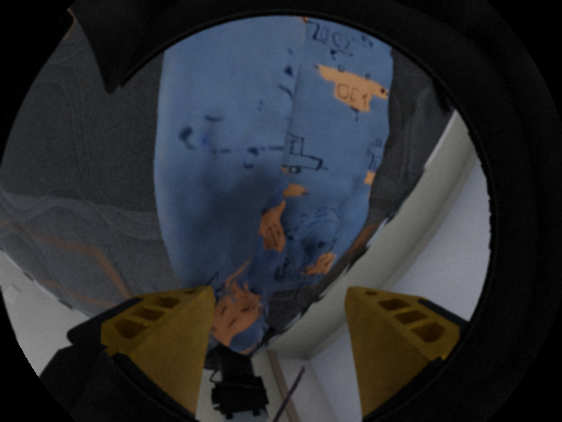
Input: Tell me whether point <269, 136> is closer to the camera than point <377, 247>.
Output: Yes.
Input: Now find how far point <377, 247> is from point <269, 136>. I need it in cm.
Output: ~122.3 cm.
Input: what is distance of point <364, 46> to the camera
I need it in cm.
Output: ~17.2 cm.
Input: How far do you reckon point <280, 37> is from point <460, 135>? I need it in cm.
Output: ~169.5 cm.
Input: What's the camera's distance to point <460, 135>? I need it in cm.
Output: ~101.0 cm.
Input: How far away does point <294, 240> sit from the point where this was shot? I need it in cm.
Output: ~24.6 cm.
